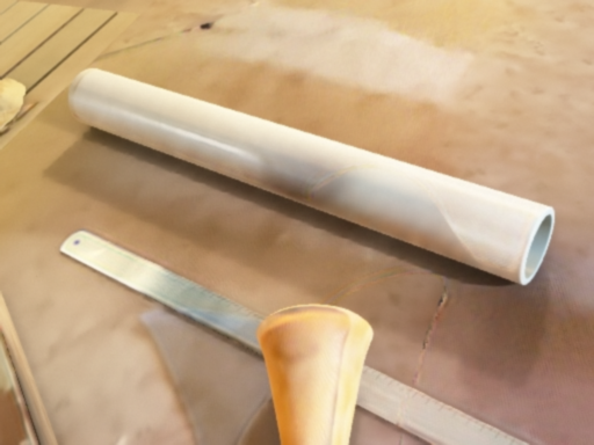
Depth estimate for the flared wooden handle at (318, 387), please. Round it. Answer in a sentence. Its depth is about 43 centimetres.
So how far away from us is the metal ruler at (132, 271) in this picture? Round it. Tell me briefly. Roughly 61 centimetres.
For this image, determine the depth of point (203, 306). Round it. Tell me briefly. 57 centimetres.
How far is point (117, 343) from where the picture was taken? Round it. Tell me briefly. 56 centimetres, roughly.
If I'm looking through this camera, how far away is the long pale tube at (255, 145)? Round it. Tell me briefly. Depth: 61 centimetres.
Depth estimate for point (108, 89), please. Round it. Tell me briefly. Close to 71 centimetres.
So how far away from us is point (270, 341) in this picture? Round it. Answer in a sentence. Point (270, 341) sits about 46 centimetres away.
